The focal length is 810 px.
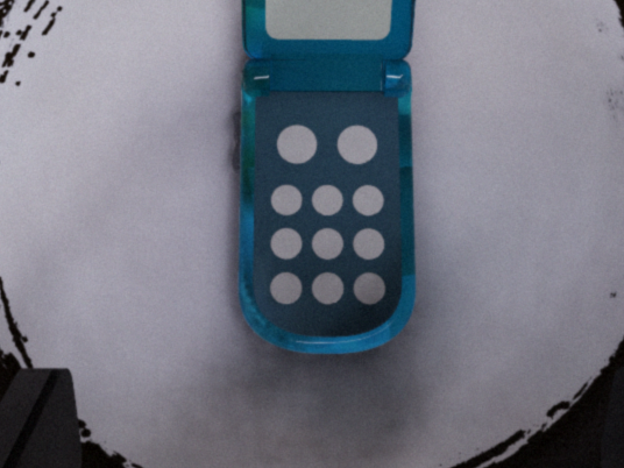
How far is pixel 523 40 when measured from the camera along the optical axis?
27.0 centimetres

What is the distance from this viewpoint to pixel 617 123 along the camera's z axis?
26.4 centimetres

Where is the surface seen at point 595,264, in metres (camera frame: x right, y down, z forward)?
(0.090, 0.010, 0.257)

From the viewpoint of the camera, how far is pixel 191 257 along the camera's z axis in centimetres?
25.5

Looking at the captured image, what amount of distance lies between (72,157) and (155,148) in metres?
0.03

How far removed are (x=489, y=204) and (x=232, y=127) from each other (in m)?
0.09

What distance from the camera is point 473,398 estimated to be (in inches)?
9.80

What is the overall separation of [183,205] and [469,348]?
101mm

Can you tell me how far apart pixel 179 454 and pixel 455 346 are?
91 millimetres

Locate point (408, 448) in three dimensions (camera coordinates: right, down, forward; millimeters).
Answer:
(29, 65, 246)

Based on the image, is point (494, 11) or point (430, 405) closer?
point (430, 405)

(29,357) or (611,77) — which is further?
(611,77)

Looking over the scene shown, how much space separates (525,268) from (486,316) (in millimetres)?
20

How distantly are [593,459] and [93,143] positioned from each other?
182 millimetres

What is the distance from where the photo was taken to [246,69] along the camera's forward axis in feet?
0.78

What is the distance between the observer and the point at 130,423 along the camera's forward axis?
0.799 ft

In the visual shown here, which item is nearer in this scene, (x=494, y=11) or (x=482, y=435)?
(x=482, y=435)

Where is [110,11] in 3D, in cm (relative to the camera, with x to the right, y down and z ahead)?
(-6.8, -7.5, 26.8)

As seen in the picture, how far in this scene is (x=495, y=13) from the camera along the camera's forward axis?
27.1 centimetres

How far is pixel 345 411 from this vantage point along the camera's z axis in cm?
24.8

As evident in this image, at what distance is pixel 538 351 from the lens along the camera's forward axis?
25.2 centimetres
